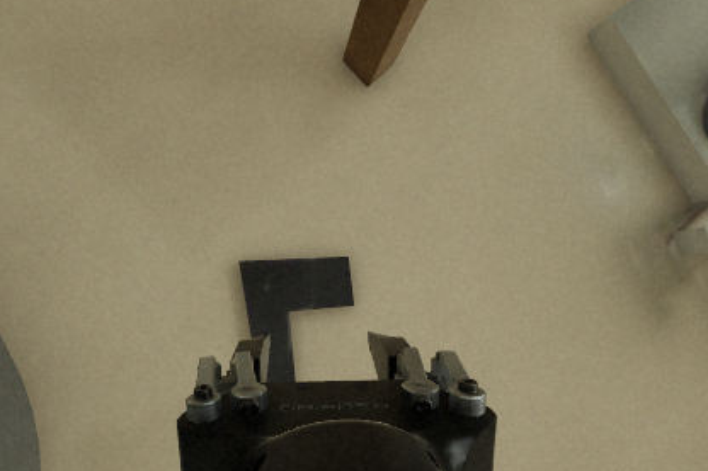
What lateral and vertical jog brings the TCP onto the line toward the spot at pixel (388,5) (inches)?
2.0 inches right / 8.3 inches up
What lateral and vertical jog brings the TCP onto the line toward the spot at pixel (635,58) (inches)?
11.6 inches right / 8.2 inches up
What lateral and vertical jog brings the TCP onto the line toward the spot at pixel (251,291) (inches)?
2.1 inches left / 0.0 inches up
How far ahead of your fingertips is the spot at pixel (635,58), counting only the way the gripper faces (inches)?
approximately 6.9 inches
What distance along the pointing axis separates the jaws from the spot at pixel (388,5) (inches)?
approximately 3.4 inches
